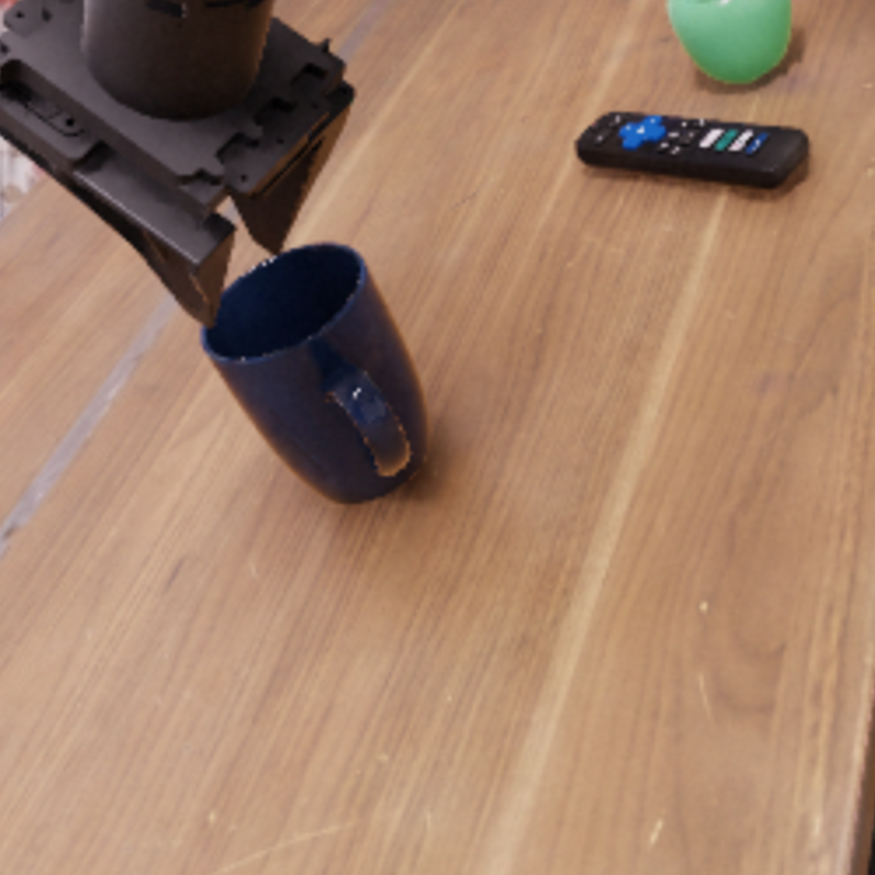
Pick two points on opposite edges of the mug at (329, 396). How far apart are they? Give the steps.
Actual span ≈ 12.5 cm
Opposite edges: (262, 262), (379, 496)
Span in pixels = sqrt((379 - 262)^2 + (496 - 262)^2) = 262 px
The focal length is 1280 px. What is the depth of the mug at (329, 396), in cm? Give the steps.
Distance = focal length * actual span / span in pixels = 1280 * 12.5 / 262 = 61.1 cm
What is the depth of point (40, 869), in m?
0.522
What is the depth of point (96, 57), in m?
0.398
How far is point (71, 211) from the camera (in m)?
1.030
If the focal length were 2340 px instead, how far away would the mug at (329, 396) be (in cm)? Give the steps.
Distance = focal length * actual span / span in pixels = 2340 * 12.5 / 262 = 111.6 cm
